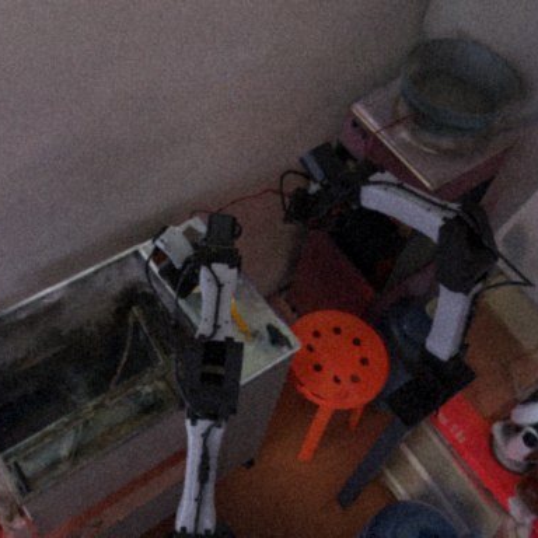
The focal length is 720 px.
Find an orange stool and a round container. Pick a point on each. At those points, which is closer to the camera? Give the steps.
Orange stool: pixel (335, 366), depth ~ 192.2 cm
Round container: pixel (439, 88), depth ~ 168.8 cm
Comparison: 168.8 < 192.2
Closer: round container
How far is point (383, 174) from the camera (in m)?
1.29
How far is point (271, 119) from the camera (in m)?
1.72
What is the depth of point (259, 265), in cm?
227.9
